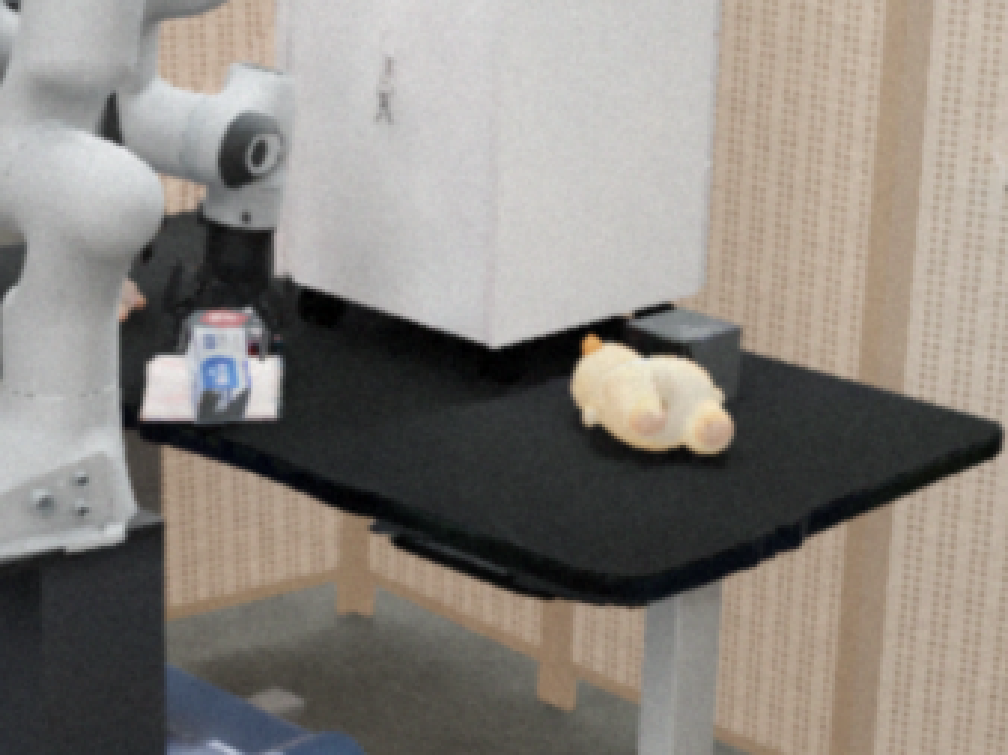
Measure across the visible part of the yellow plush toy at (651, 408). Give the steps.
Physical size ≈ 10.3 cm
Edge pixels: (642, 447), (663, 358)
Size in pixels = √((663 − 642)² + (447 − 358)²) = 91 px
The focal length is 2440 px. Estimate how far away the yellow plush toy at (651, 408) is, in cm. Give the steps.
Depth = focal length × physical size ÷ size in pixels = 2440 × 10.3 ÷ 91 = 276.2 cm
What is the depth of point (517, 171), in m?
2.81
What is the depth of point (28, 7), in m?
2.25
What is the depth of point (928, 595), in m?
3.30
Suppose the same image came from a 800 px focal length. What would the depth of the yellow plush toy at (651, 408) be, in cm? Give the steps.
Depth = focal length × physical size ÷ size in pixels = 800 × 10.3 ÷ 91 = 90.5 cm
